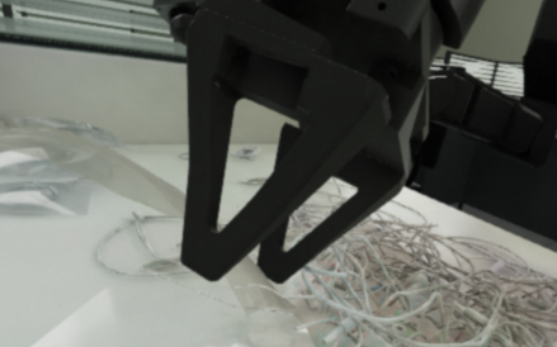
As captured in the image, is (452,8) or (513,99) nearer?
(452,8)

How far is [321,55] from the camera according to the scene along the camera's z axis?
0.111m

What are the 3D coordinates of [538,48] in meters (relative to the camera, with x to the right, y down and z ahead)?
(0.455, -0.216, 0.626)

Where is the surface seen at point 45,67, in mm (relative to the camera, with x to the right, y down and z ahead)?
(-302, -135, 588)

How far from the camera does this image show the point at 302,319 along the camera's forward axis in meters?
0.220

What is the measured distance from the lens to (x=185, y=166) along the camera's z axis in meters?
0.556

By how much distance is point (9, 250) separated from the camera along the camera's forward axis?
30.2 cm

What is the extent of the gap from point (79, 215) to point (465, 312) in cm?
33.1

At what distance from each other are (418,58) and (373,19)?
2.7 centimetres

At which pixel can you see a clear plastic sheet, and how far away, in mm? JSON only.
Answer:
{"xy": [88, 153], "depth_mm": 211}

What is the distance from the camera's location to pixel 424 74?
0.436 feet

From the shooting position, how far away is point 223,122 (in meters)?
0.133

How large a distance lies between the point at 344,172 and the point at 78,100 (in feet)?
1.770

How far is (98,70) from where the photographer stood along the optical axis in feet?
2.016

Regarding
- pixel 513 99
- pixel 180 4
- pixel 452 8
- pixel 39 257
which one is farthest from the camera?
pixel 513 99

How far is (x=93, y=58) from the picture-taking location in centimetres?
60.8

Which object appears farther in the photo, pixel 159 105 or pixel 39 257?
pixel 159 105

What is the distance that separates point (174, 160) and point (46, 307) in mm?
360
